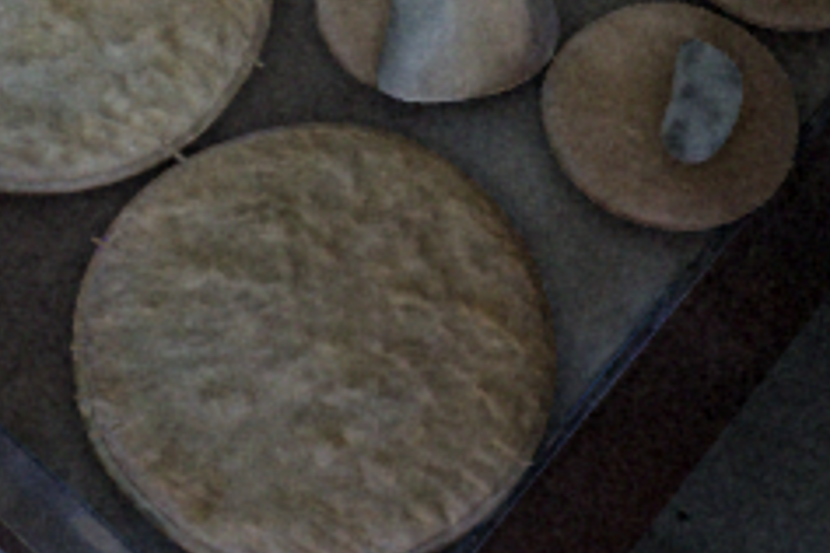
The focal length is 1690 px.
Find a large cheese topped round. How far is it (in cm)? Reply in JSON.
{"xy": [351, 267], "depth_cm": 102.2}
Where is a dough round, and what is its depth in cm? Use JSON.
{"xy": [583, 110], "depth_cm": 106.6}
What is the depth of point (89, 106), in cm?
108.3
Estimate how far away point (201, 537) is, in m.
0.948
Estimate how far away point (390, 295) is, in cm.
101.0
